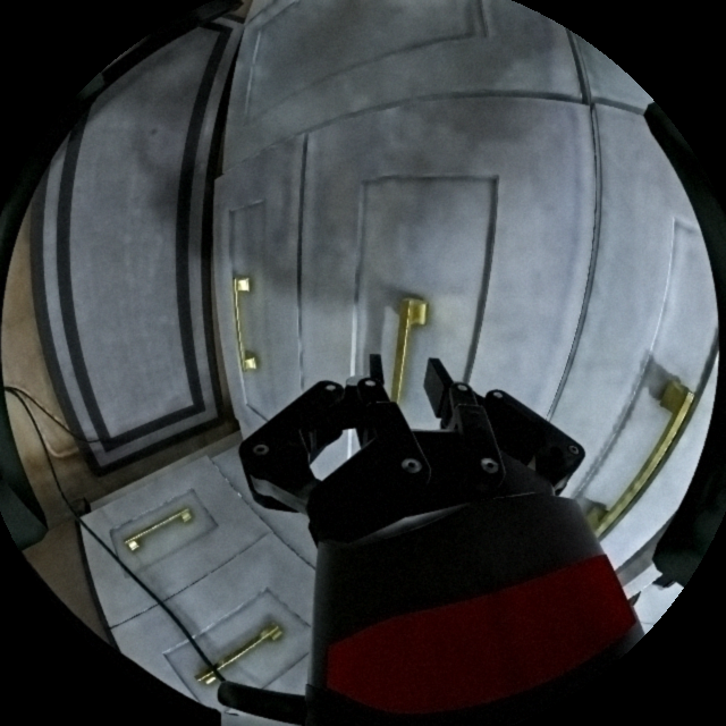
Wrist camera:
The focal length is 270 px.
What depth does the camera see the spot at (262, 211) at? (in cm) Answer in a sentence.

From the viewpoint of this photo, the spot at (262, 211) is 31.3 cm away.

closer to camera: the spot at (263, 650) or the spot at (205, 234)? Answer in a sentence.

In this photo, of the spot at (263, 650) and the spot at (205, 234), the one closer to the camera is the spot at (263, 650).

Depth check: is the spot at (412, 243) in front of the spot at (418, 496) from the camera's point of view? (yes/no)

no

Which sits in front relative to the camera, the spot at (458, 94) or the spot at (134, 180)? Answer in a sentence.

For the spot at (458, 94) versus the spot at (134, 180), closer to the camera is the spot at (458, 94).

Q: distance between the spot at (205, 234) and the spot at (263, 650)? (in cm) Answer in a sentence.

distance from the spot at (205, 234) to the spot at (263, 650) is roughly 78.3 cm

